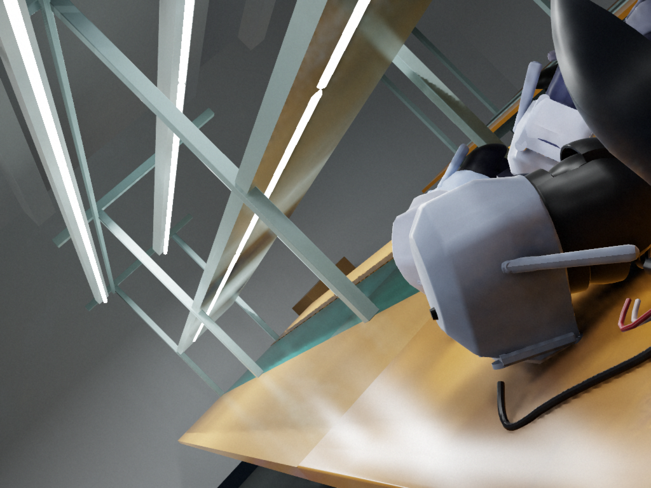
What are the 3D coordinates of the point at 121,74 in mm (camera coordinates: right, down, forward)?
(-466, -386, 1714)

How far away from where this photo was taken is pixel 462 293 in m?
0.533

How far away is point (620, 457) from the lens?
14.77 inches

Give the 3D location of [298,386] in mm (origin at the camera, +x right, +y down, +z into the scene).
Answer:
(-64, 341, 1796)

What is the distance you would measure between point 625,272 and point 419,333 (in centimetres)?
55.0

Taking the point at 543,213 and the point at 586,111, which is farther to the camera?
the point at 543,213

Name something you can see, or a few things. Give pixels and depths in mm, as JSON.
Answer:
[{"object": "black cable", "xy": [641, 359], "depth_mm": 435}]

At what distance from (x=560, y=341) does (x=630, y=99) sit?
41.9 centimetres

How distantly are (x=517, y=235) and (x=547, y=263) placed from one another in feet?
0.094

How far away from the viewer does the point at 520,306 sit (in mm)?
540

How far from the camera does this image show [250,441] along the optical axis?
1.684 m

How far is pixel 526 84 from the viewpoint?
930 millimetres

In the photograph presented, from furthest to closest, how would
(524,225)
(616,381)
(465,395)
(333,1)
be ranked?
(333,1)
(465,395)
(524,225)
(616,381)

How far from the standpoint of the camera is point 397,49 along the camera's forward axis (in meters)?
1.793

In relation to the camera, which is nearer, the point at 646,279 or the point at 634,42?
the point at 634,42

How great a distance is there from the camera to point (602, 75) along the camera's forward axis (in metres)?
0.160

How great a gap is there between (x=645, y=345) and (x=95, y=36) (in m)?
1.549

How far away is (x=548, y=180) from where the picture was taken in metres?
0.555
